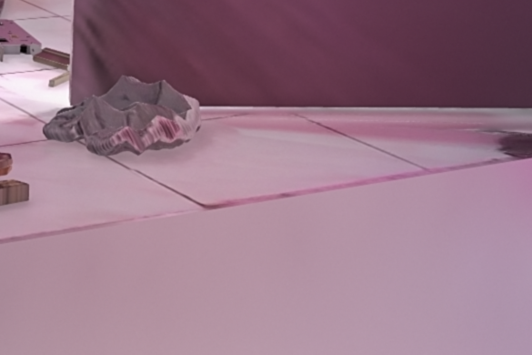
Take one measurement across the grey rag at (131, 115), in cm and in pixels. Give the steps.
Actual size ≈ 16.7 cm
Endpoints: (55, 115), (200, 115)
Size in the image = 200 − 55 = 145 px
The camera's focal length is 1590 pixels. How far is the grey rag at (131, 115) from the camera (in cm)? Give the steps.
Depth = focal length × actual size / size in the image = 1590 × 16.7 / 145 = 183.1 cm
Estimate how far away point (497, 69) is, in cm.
205.4
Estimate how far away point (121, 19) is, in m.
1.933
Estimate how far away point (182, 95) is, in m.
1.895
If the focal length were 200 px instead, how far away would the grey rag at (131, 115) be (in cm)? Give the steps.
Depth = focal length × actual size / size in the image = 200 × 16.7 / 145 = 23.0 cm
